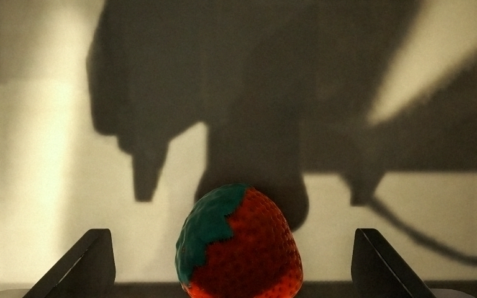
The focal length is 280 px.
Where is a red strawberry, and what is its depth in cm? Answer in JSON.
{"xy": [230, 236], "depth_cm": 8.8}
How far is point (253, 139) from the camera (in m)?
0.117
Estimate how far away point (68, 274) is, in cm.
7.5
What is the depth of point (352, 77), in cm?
11.1
